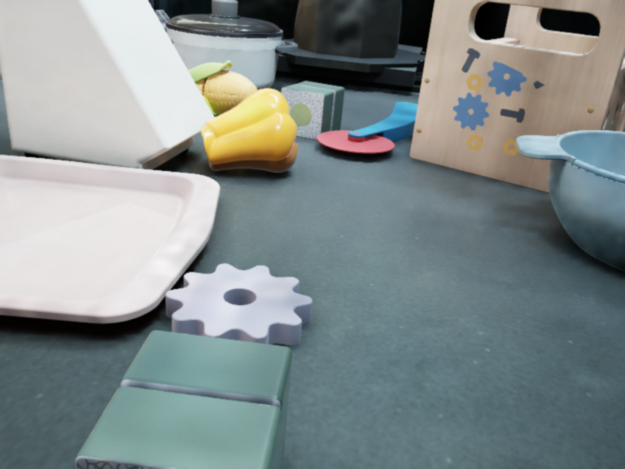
camera distance difference the toy vegetable at (210, 67) vs the pink rectangular slab at (88, 260): 8.9 in
the pot lid at (207, 25) depth value: 21.8 in
measured depth of the blue curved toy at (396, 121): 19.3 in
lens-to-point (85, 141) distance: 13.7 in
viewer distance to point (416, 120): 16.9 in
